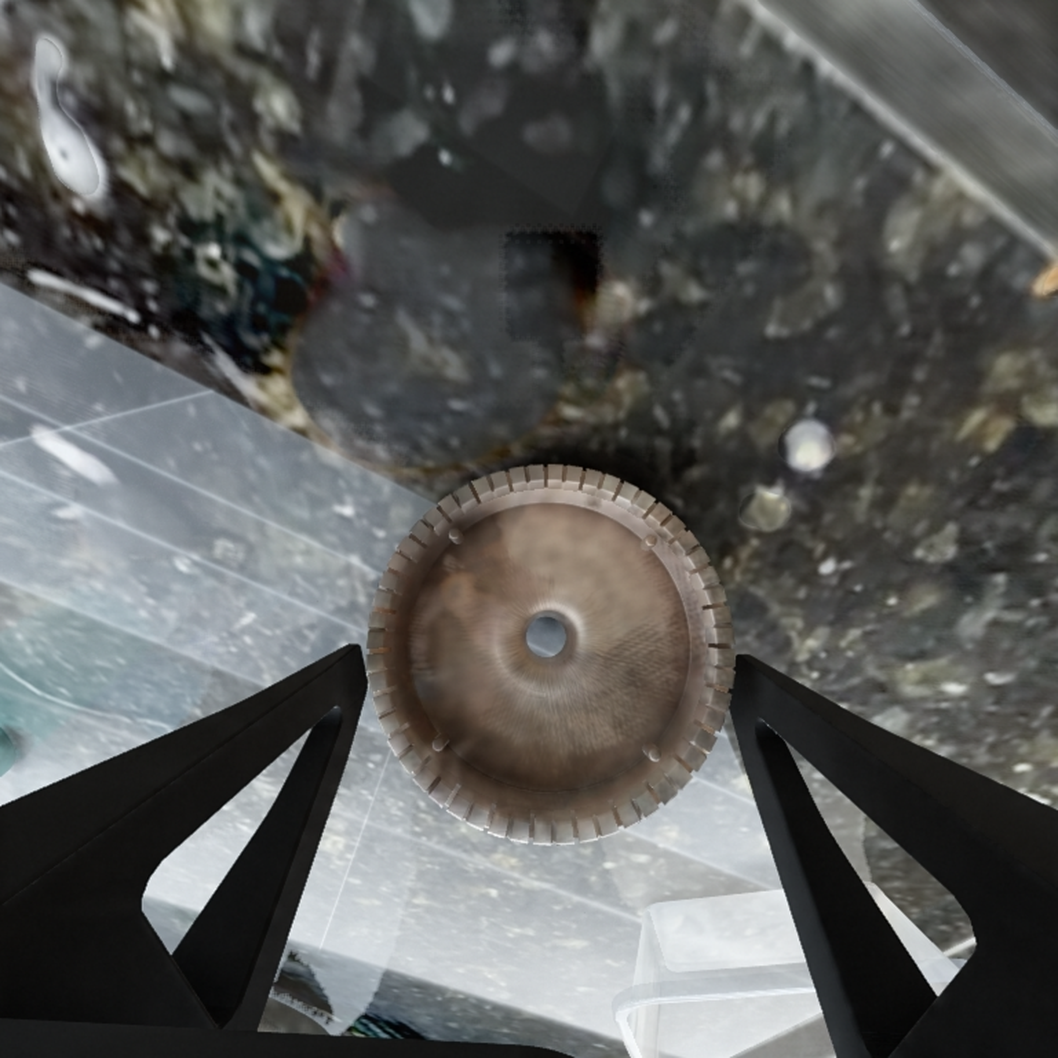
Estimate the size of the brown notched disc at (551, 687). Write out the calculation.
Real size ≈ 7.9 cm
Edge pixels: (551, 464), (551, 844)
Apparent size = 844 - 464 = 380 px
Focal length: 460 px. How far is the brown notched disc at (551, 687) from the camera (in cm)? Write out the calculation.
Depth = focal length × real size / apparent size = 460 × 7.9 / 380 = 9.6 cm
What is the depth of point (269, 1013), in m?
0.249
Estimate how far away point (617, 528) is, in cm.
11.1
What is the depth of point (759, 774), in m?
0.096
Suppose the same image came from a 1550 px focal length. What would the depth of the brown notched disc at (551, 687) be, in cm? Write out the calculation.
Depth = focal length × real size / apparent size = 1550 × 7.9 / 380 = 32.2 cm
